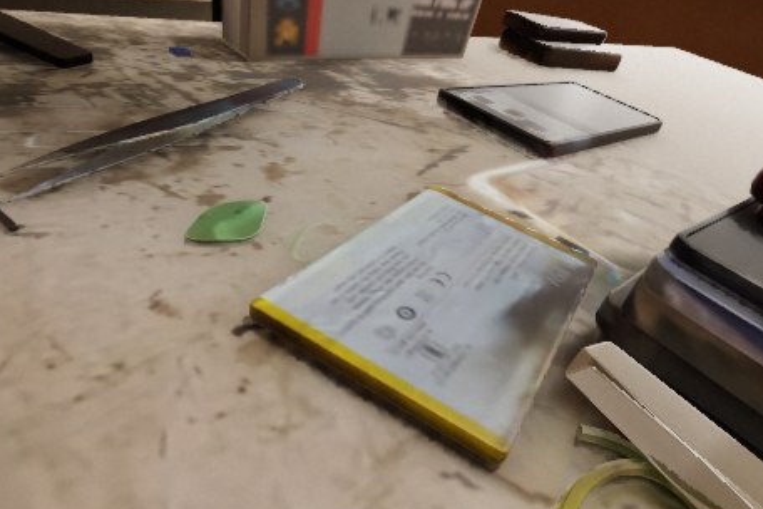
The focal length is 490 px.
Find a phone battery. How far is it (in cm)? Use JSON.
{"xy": [404, 320], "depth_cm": 11.5}
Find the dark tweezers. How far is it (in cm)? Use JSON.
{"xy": [194, 121], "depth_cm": 17.3}
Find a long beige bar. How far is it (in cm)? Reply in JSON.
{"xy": [634, 397], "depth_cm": 10.0}
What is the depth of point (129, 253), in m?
0.120
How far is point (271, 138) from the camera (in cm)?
18.9
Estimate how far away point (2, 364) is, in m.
0.090
